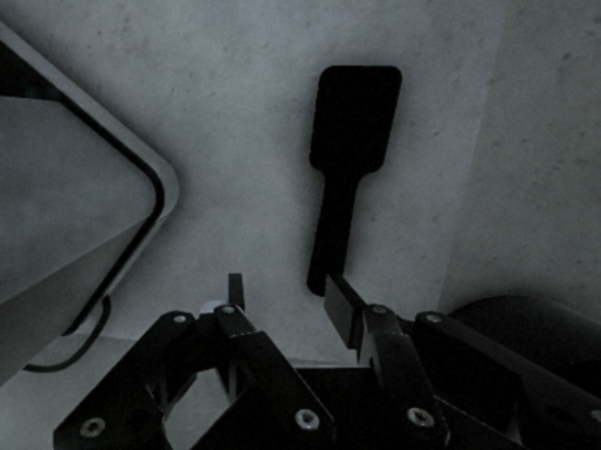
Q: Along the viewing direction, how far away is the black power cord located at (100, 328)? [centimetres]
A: approx. 22.8 centimetres
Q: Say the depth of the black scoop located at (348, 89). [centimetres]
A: approx. 19.2 centimetres
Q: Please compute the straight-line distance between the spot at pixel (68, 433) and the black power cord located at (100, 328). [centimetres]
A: approx. 21.4 centimetres
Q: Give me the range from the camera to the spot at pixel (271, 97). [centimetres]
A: approx. 20.6 centimetres
